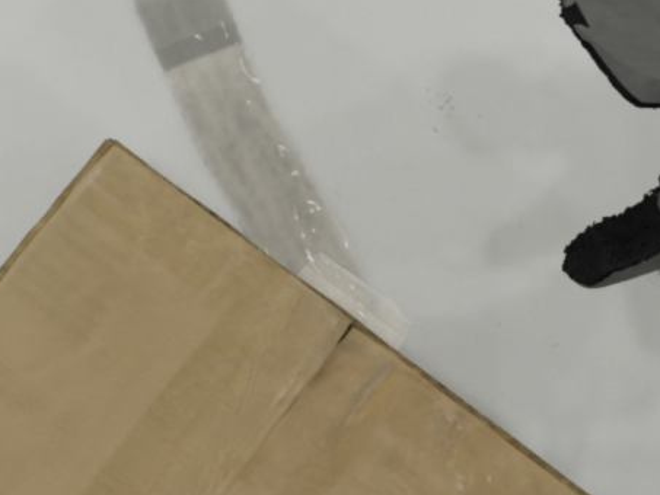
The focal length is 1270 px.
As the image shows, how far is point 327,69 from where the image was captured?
2.225 feet

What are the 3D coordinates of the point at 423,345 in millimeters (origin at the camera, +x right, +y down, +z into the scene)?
(48, 51, 656)

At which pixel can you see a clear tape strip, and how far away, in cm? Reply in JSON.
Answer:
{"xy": [267, 163], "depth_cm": 65.9}

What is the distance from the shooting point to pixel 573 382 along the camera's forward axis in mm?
661

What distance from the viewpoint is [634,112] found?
27.29 inches

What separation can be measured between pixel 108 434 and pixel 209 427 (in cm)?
3.7

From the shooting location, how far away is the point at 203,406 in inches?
18.57

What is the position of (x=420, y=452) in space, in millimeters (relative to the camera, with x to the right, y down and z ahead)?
(34, 77, 479)

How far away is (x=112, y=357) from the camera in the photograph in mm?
472

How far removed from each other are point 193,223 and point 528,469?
159 mm

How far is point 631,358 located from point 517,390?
64mm

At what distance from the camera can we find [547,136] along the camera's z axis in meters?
0.685

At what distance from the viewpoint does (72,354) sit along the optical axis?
18.56 inches

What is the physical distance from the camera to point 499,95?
27.02 inches

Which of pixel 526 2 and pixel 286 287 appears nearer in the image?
pixel 286 287

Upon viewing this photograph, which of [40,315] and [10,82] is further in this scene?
[10,82]

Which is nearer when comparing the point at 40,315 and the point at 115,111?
the point at 40,315
